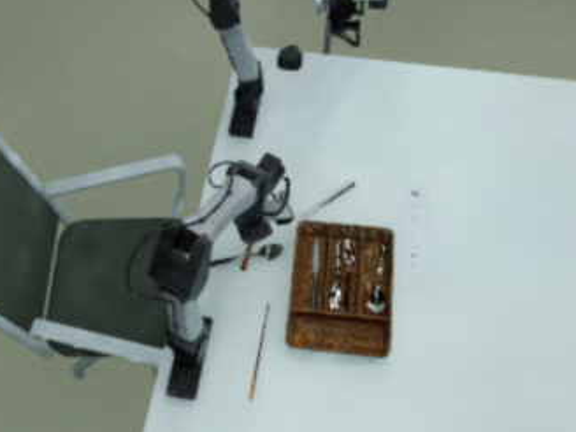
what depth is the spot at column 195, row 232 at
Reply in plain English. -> That's 1.0 metres.
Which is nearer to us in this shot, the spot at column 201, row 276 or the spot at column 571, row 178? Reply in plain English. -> The spot at column 201, row 276 is in front.
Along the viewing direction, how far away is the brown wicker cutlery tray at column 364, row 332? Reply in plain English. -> 1.4 metres, roughly.
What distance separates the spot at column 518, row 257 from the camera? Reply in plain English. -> 1.5 metres.
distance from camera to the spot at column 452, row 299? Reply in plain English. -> The camera is 1.5 metres from the spot at column 452, row 299.
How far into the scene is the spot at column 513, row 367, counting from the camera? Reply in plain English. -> Close to 1.4 metres.
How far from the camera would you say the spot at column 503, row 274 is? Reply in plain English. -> The spot at column 503, row 274 sits about 1.5 metres away.
